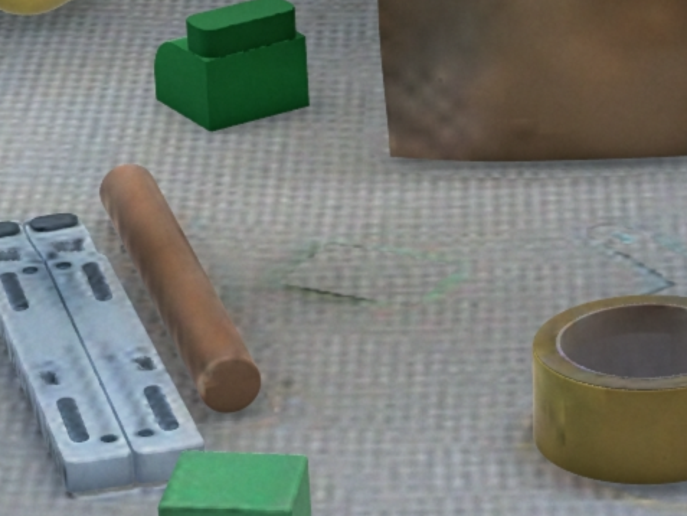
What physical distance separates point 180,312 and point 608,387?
0.777ft

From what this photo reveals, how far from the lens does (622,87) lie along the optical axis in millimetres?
1936

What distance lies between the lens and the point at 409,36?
6.354ft

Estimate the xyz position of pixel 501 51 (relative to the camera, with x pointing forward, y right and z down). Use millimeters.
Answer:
(1931, 81, -105)

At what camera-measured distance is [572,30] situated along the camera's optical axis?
192.4 cm

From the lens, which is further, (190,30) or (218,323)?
(190,30)

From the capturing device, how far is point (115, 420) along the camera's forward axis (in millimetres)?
1667

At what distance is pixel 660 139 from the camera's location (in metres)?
1.948

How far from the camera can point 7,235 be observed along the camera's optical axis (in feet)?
6.108

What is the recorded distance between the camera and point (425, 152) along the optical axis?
196.5cm

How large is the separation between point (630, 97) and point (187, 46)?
246 millimetres

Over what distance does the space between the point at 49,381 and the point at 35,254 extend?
13.9 cm

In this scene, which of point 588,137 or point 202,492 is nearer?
point 202,492

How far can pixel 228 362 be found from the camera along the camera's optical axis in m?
1.689

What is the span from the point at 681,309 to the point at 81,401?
270 millimetres

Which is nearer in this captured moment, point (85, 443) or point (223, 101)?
point (85, 443)

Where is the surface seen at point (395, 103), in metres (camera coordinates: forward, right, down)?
(1.956, 0.027, -0.080)
